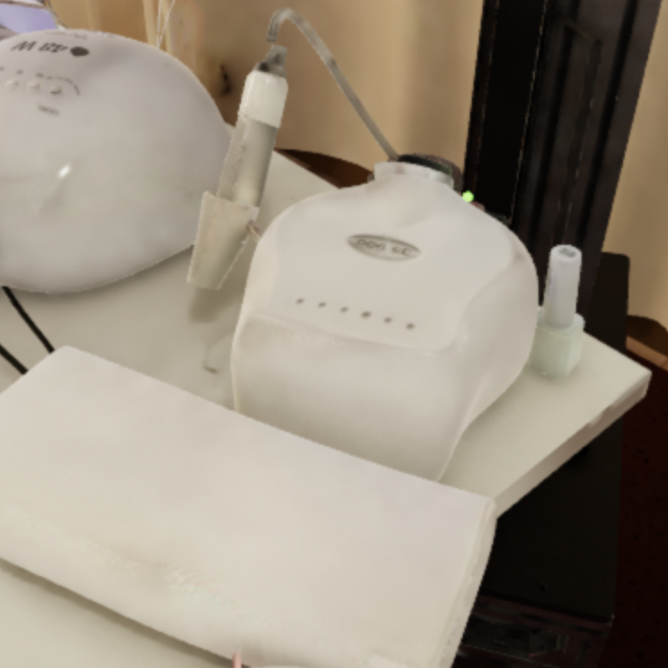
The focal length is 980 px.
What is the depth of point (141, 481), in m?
0.382
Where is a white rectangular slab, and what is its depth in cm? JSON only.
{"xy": [339, 582], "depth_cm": 35.1}
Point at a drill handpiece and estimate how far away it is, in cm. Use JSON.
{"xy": [254, 99], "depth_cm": 47.8}
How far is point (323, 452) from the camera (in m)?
0.396
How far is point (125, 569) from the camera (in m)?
0.363
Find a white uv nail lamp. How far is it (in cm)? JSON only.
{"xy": [81, 159], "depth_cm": 52.7}
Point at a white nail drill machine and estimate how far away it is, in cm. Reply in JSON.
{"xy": [415, 265], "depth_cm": 43.3}
